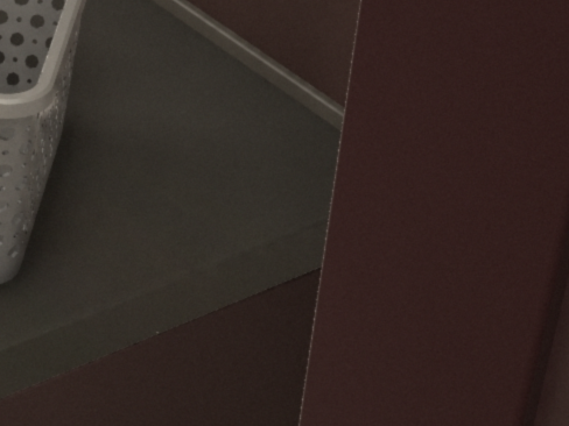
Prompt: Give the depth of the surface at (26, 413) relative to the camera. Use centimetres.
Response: 78.3 centimetres

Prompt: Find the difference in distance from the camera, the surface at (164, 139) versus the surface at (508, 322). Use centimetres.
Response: 43.8 centimetres

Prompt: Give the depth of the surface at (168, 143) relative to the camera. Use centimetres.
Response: 89.2 centimetres

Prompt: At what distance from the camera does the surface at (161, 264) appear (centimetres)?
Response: 81.1 centimetres

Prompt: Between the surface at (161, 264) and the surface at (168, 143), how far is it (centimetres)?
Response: 9.7 centimetres

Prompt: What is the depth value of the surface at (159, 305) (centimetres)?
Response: 80.5 centimetres

